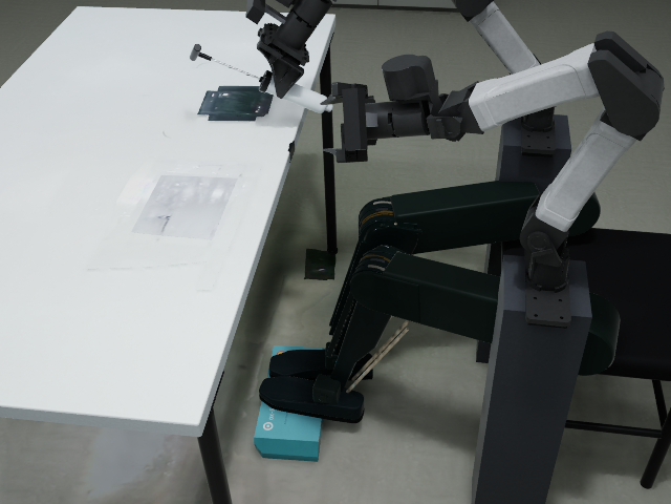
**What's the range from the camera to the air pump seen at 297,97?**
5.1 feet

**Please determine how far apart the dark cross-shaped sheet seen at 243,105 and the air pump seen at 297,97 are.**
0.6 feet

**how far apart the clear plastic sheet seen at 199,206 and the point at 475,85**
1.8 feet

**Depth to the clear plastic sheet seen at 199,206, please.**
4.7 feet

**What's the depth of the teal carton seen at 279,440 in this frame?**
6.2 feet

